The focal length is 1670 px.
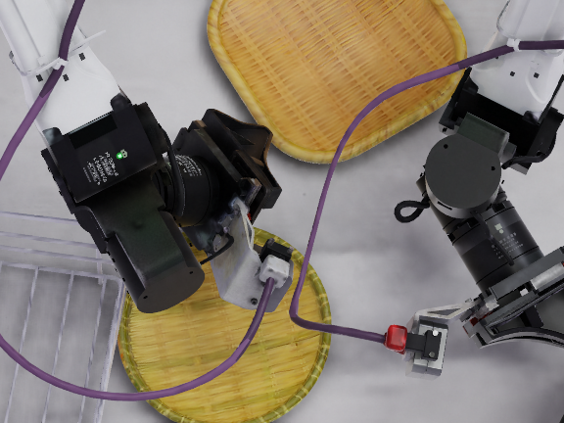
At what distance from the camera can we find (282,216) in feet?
4.779

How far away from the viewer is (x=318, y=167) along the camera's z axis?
1.470 meters

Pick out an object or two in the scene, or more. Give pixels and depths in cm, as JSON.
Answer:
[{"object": "white wire dish rack", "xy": [110, 355], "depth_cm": 129.9}]

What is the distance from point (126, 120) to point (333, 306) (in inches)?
12.60

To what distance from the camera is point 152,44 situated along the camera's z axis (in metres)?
1.505

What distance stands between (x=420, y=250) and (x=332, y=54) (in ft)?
0.643

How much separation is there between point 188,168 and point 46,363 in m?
0.231

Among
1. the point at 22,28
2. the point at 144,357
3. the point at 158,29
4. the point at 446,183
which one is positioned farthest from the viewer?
the point at 158,29

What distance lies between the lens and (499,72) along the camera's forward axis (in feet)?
4.132

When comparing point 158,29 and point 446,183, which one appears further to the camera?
point 158,29

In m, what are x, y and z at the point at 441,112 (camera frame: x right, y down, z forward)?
(0.142, -0.089, 1.485)

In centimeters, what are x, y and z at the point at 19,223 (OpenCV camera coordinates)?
(-22.9, 1.1, 145.6)

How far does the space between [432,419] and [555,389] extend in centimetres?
10.9

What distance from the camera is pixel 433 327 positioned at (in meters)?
1.289

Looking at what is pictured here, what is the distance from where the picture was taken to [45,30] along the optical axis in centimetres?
114.8

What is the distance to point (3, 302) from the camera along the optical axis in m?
1.435

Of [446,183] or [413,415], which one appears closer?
[446,183]

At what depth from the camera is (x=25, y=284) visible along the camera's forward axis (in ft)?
4.723
